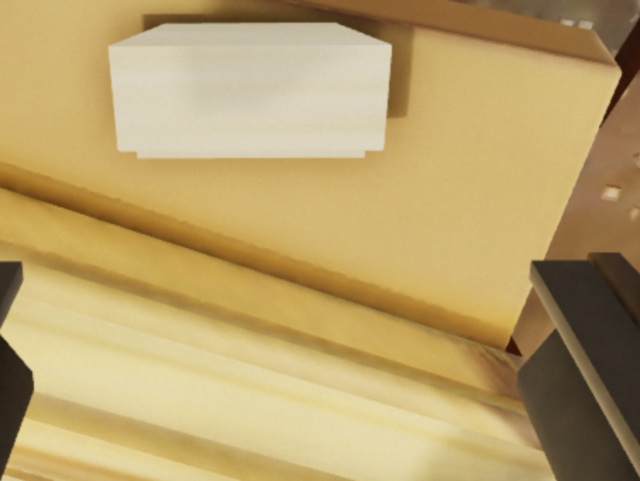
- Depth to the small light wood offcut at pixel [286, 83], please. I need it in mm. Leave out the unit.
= 181
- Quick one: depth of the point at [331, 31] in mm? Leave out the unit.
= 182
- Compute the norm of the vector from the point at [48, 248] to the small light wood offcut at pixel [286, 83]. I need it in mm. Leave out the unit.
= 54
